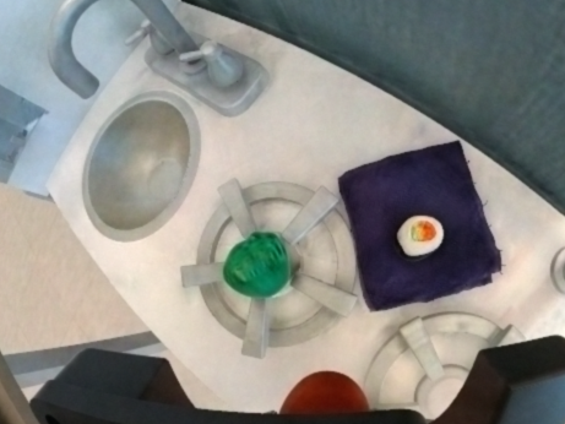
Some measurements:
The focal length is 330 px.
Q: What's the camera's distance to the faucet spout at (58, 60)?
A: 0.184 m
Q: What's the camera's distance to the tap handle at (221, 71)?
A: 0.266 m
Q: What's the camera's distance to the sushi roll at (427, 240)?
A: 0.200 m
